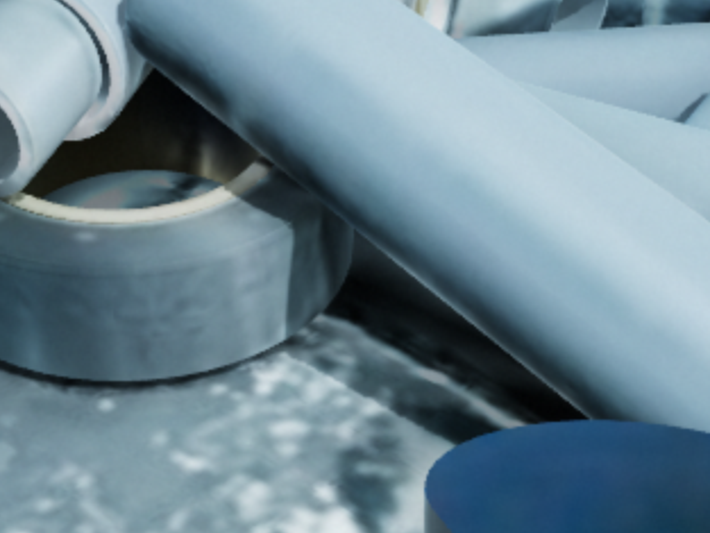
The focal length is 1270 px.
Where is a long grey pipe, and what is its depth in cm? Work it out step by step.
Position in the image: (454, 216)
Opposite edges: (435, 292), (561, 116)
Size in pixels = sqrt((561 - 435)^2 + (292 - 116)^2) = 216 px
Actual size: about 2.5 cm
Depth = focal length * actual size / size in pixels = 1270 * 2.5 / 216 = 14.7 cm
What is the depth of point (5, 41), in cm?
15.6
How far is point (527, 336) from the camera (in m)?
0.14
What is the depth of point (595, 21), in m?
0.23
